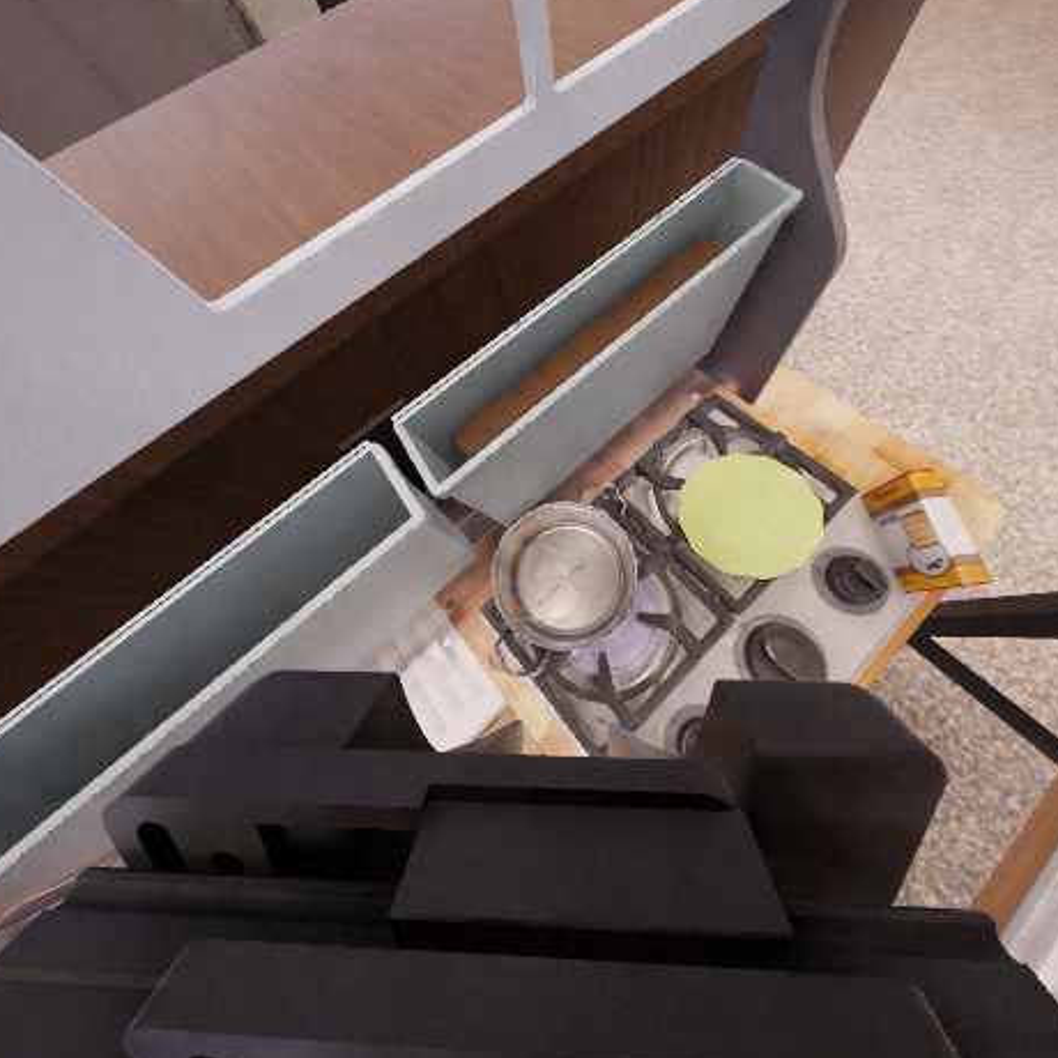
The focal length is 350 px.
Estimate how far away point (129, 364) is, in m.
0.09
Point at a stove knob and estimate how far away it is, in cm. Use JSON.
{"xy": [849, 589], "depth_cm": 23.8}
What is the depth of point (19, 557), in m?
0.20
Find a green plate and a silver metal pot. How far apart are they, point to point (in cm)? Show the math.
Green plate: at (769, 523), depth: about 25.0 cm
Silver metal pot: at (555, 562), depth: about 26.3 cm
Offset across the image: about 15.8 cm
Depth offset = 26.3 - 25.0 = 1.3 cm
Distance = sqrt(offset across the image^2 + depth offset^2) = sqrt(15.8^2 + 1.3^2) = 15.9 cm
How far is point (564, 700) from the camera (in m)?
0.25
